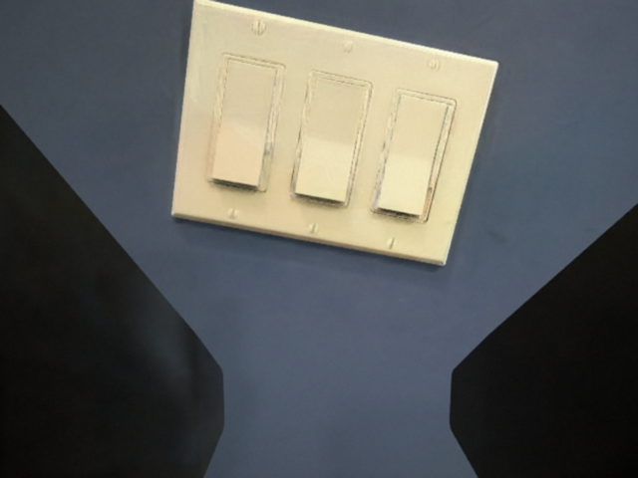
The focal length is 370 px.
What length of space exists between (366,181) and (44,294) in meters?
0.187

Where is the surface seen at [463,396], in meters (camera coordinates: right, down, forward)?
(0.025, 0.028, 0.064)

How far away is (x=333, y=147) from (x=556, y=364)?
0.561 feet

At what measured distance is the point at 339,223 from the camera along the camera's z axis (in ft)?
0.684

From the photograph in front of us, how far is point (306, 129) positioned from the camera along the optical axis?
0.196 meters

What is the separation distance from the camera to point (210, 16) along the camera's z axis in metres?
0.185

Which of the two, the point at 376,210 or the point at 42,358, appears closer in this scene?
the point at 42,358

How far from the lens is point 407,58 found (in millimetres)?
191

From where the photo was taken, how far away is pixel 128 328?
0.121ft

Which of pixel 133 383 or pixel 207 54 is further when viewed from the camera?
pixel 207 54

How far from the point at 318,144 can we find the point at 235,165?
0.150 ft

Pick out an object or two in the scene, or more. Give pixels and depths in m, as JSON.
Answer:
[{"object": "light switch rocker", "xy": [416, 128], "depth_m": 0.196}, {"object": "light switch panel", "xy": [212, 40], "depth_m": 0.188}]

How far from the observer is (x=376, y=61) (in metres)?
0.191

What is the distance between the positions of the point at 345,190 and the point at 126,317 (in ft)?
0.558

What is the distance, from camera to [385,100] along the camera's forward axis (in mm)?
195

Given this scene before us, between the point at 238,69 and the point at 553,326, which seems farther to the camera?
the point at 238,69

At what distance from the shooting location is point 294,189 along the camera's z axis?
0.203m

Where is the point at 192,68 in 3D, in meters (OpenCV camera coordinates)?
(-0.065, -0.088, 0.190)
